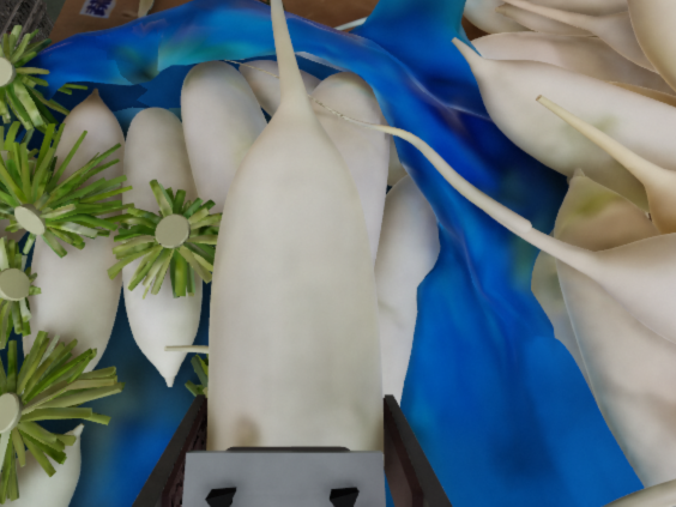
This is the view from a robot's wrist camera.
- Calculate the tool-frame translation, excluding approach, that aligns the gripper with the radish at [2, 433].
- Left: 17.4cm, down: 5.5cm.
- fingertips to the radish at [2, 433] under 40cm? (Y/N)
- Y.
